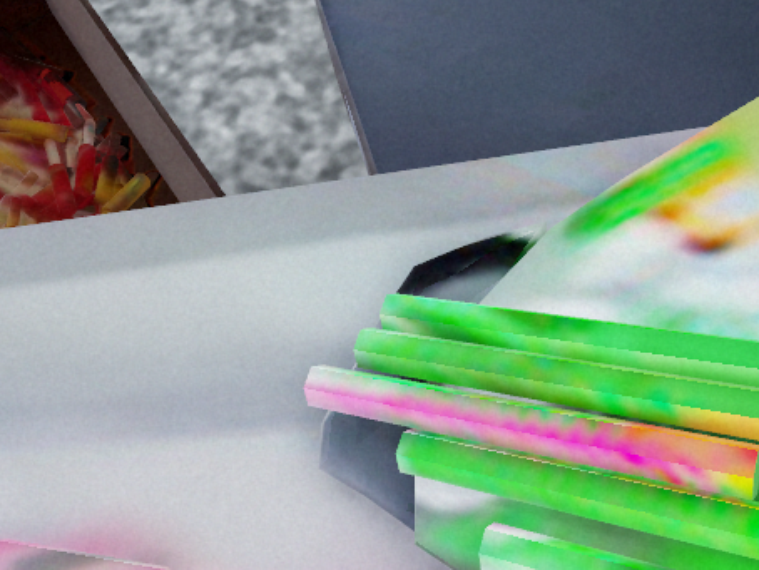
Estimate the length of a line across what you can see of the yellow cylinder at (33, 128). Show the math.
Physical size: about 4.6 cm
Edge pixels: (10, 125), (66, 134)
Apparent size = sqrt((66 - 10)^2 + (134 - 125)^2) = 57 px
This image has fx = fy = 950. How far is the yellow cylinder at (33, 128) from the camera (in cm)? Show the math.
Depth = focal length * physical size / apparent size = 950 * 4.6 / 57 = 76.7 cm
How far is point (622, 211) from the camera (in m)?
0.257
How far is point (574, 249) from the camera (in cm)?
25.4
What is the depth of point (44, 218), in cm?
72.7
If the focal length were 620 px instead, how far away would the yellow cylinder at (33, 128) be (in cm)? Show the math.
Depth = focal length * physical size / apparent size = 620 * 4.6 / 57 = 50.0 cm
